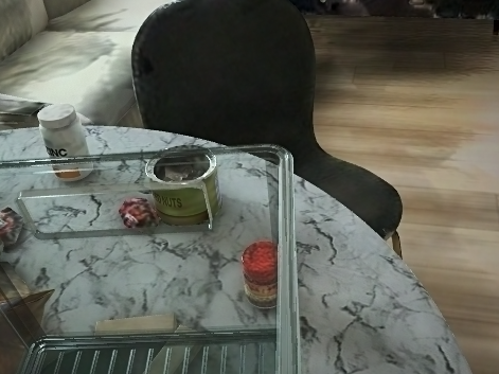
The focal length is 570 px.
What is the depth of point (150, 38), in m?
1.175
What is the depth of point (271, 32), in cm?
126.6
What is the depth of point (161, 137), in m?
0.851
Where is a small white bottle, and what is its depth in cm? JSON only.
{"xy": [67, 124], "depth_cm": 72.6}
